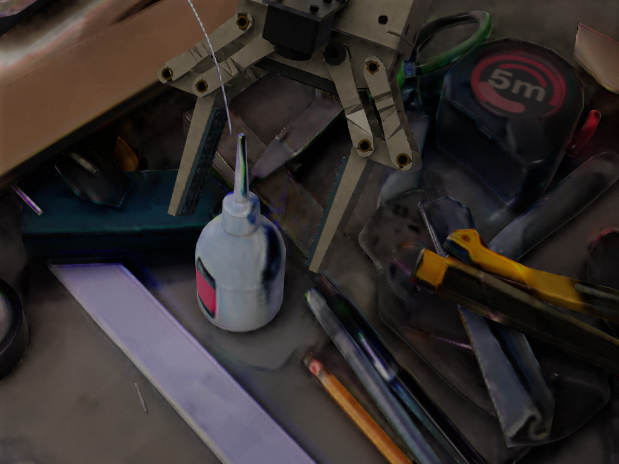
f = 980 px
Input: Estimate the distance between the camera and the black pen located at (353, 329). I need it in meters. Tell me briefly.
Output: It's 0.471 metres away.
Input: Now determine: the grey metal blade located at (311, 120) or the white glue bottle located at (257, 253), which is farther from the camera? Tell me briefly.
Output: The grey metal blade lies farther out.
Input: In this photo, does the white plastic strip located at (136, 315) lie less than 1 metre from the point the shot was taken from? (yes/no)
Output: yes
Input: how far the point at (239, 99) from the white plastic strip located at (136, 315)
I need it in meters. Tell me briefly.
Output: They're about 0.167 metres apart.
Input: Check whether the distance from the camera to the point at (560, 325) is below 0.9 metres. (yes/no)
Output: yes
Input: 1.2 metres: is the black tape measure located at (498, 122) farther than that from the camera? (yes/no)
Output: no
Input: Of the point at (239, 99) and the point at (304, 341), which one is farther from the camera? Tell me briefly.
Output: The more distant is the point at (239, 99).
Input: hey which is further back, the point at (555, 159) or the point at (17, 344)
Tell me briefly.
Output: The more distant is the point at (555, 159).
